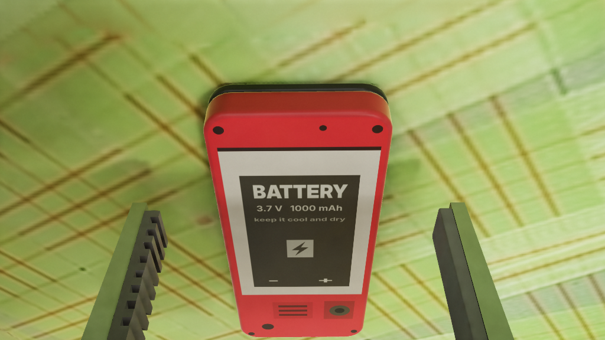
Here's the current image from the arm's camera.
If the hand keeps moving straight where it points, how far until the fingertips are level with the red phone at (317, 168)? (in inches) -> 0.3
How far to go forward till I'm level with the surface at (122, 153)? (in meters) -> 0.022
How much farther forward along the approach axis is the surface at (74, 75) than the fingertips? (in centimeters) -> 2.0
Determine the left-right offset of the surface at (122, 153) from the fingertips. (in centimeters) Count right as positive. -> -5.0
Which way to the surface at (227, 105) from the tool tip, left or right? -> left
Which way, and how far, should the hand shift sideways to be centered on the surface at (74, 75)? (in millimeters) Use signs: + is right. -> -55
